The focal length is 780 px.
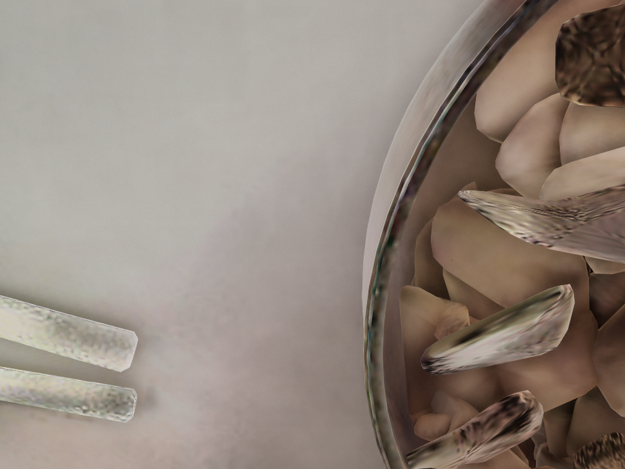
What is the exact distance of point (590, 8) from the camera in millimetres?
151

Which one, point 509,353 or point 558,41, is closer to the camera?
point 558,41

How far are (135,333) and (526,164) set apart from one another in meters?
0.128

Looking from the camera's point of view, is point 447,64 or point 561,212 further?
point 447,64

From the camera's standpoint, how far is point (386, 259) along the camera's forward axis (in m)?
0.139

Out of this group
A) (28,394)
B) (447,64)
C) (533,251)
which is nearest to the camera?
(447,64)

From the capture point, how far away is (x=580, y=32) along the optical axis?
128 mm

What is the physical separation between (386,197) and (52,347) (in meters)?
0.121

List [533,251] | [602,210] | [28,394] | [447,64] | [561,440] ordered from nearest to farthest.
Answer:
[602,210], [447,64], [533,251], [561,440], [28,394]

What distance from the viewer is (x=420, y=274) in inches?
7.58

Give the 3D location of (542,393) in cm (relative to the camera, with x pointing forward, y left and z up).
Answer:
(17.8, -5.3, -3.6)

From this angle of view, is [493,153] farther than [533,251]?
Yes

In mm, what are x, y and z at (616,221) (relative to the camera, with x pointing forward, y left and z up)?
(121, -47, 2)

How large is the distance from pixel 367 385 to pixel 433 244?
0.037 meters

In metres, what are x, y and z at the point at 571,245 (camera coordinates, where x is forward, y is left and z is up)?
(0.123, -0.041, -0.002)

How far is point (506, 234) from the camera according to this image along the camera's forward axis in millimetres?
166

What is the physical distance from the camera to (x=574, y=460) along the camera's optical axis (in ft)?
0.504

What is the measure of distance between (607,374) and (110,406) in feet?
0.459

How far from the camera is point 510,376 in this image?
0.178m

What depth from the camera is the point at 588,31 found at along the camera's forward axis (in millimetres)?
128

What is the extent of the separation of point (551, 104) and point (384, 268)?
4.9cm

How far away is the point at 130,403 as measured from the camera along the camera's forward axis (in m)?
0.233

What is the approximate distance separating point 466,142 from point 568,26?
0.244 ft
